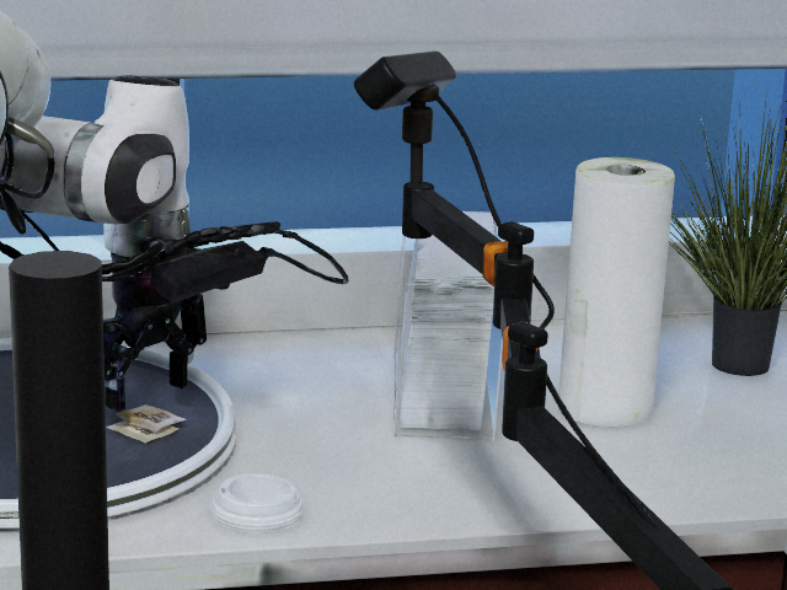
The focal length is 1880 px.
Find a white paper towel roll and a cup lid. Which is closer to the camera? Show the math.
White paper towel roll: pixel (628, 343), depth ≈ 205.7 cm
Cup lid: pixel (250, 503), depth ≈ 181.7 cm
Compare the depths: 181.7 < 205.7
Closer to the camera: cup lid
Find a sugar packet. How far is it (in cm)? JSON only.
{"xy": [117, 427], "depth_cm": 199.3}
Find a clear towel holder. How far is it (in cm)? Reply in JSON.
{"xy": [438, 343], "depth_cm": 201.0}
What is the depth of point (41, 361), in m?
0.71
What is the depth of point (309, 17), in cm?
230.7
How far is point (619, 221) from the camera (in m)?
2.01
